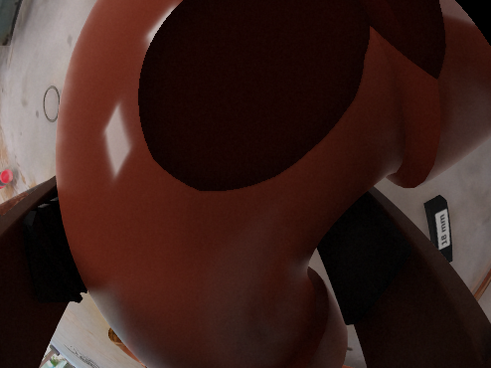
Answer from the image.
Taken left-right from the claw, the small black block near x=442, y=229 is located 20.6cm to the right.
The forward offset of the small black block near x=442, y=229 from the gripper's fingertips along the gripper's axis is 5.2cm.
